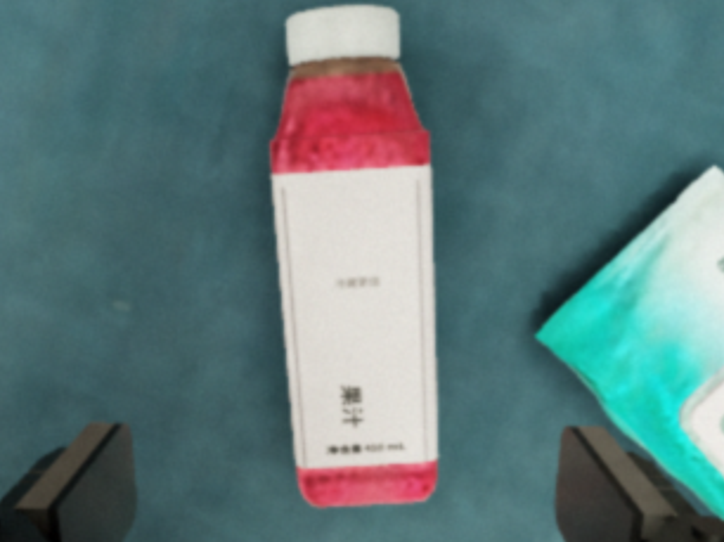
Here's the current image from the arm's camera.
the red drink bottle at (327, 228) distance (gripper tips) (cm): 11.8
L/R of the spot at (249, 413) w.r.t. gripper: left
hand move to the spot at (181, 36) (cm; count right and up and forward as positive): -6.6, 10.0, 17.3
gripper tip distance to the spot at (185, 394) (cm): 19.2
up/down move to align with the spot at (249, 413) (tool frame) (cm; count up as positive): -5.9
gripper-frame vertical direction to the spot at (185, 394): down
